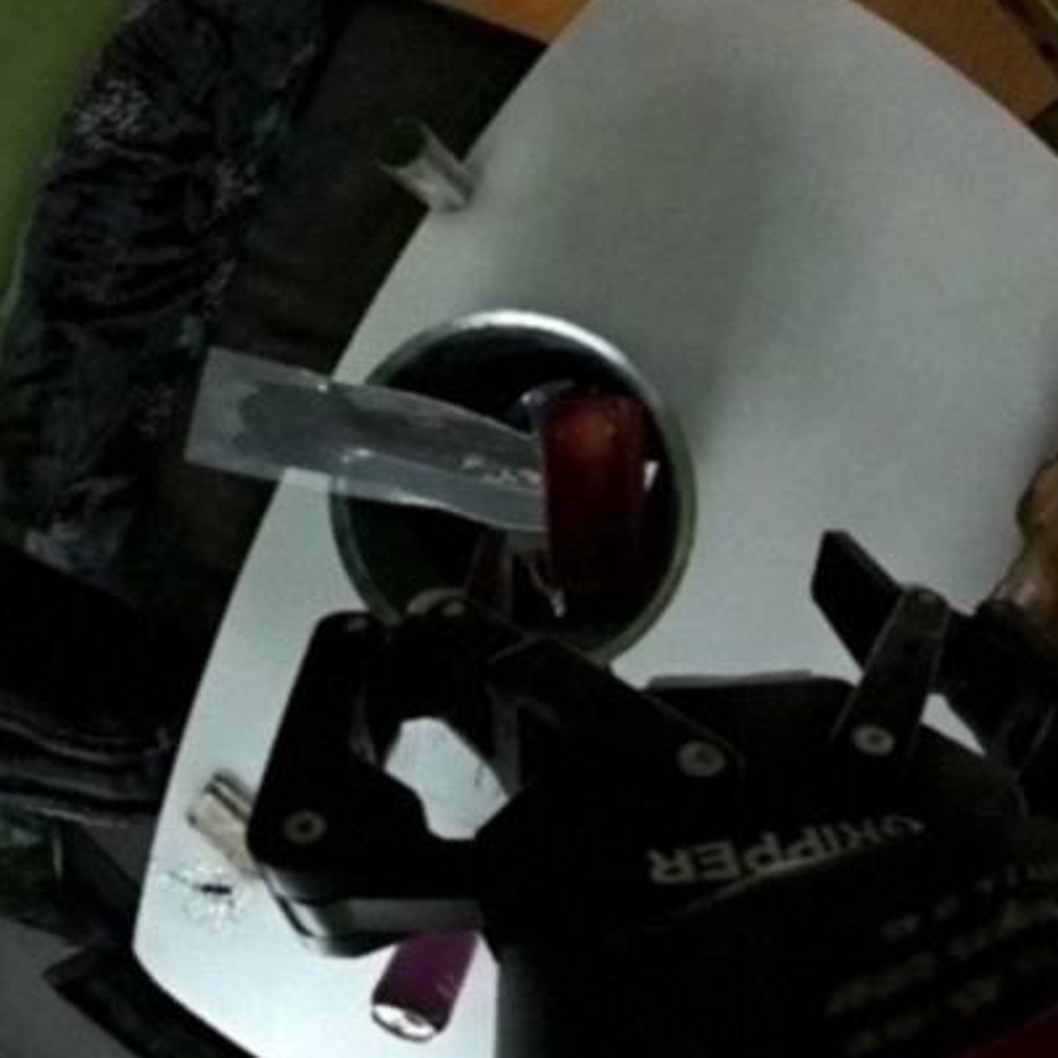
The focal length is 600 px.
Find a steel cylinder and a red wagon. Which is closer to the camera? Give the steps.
Steel cylinder: at (418, 146), depth: about 26.2 cm
Red wagon: at (600, 449), depth: about 29.3 cm
Compare the depths: 26.2 < 29.3
Answer: steel cylinder
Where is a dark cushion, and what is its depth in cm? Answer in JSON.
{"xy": [40, 463], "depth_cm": 52.2}
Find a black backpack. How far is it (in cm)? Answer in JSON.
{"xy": [38, 676], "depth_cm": 47.9}
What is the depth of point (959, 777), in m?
0.07
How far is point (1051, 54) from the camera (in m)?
0.28
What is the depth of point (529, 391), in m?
0.34
